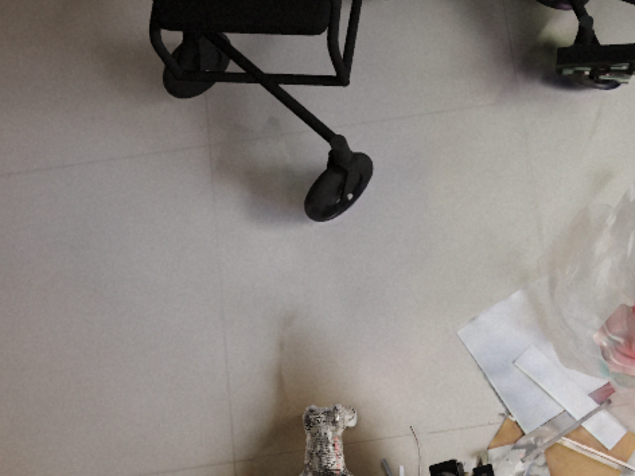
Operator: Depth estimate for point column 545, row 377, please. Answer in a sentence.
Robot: The camera sees point column 545, row 377 at a depth of 2.27m.
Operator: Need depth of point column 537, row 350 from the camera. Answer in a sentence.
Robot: Measured from the camera, point column 537, row 350 is 2.29m away.
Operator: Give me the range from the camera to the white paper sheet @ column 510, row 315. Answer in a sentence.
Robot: The estimated depth of the white paper sheet @ column 510, row 315 from the camera is 2.33m.
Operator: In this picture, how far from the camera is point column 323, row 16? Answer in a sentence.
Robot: The estimated depth of point column 323, row 16 from the camera is 2.07m.
